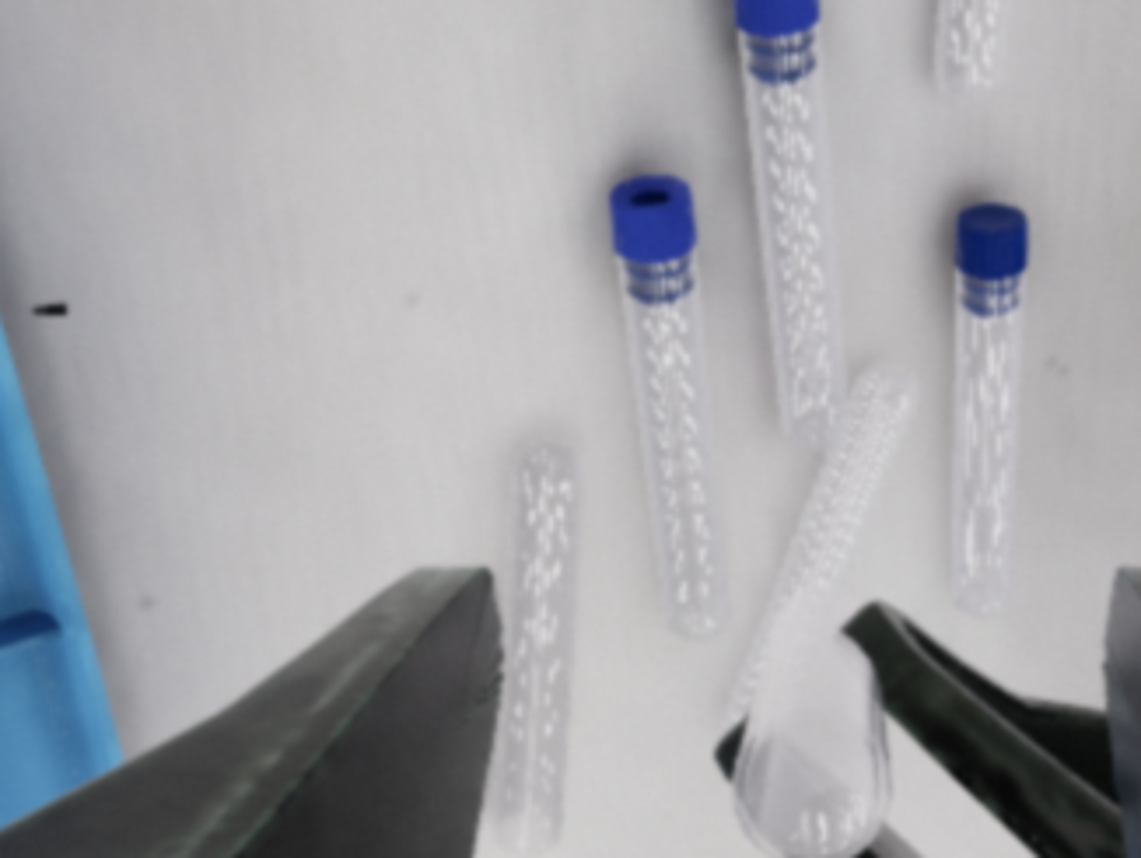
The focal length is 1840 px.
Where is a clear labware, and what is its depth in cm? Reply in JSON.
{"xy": [803, 733], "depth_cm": 13.0}
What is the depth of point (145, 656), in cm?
27.3
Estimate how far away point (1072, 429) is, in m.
0.36
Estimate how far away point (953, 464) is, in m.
0.35
